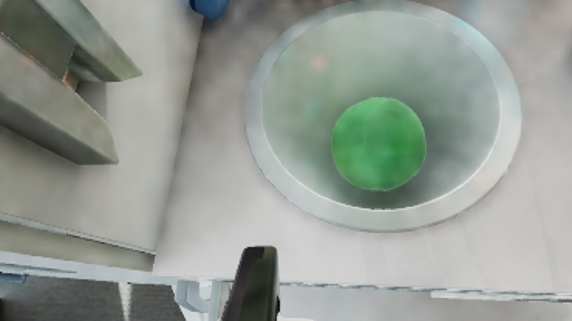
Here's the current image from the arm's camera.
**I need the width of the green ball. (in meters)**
Around 0.060 metres, I'd say.

